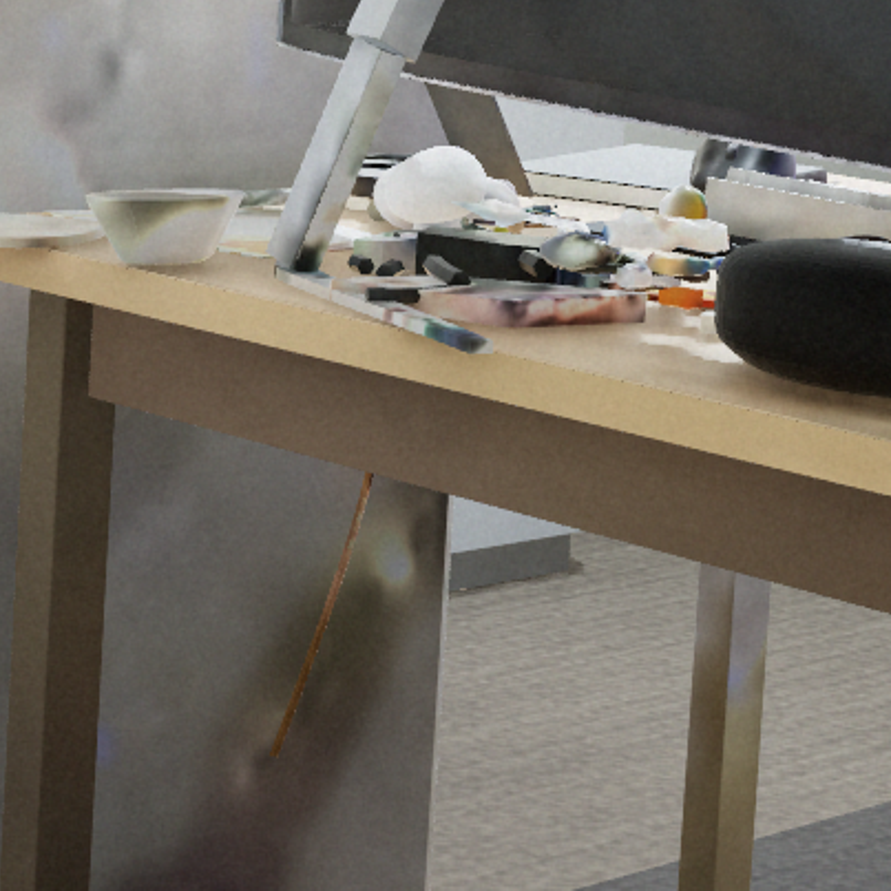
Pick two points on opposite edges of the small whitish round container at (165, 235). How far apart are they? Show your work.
True size: about 4.0 cm
Endpoints: (165, 190), (165, 265)
Size in pixels = 265 - 190 = 75 px
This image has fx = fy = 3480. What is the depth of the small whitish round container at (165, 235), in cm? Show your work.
Depth = focal length * true size / size in pixels = 3480 * 4.0 / 75 = 185.6 cm
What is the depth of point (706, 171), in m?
2.204
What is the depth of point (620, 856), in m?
3.311
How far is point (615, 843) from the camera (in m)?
3.351
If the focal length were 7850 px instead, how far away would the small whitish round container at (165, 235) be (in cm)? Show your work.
Depth = focal length * true size / size in pixels = 7850 * 4.0 / 75 = 418.7 cm
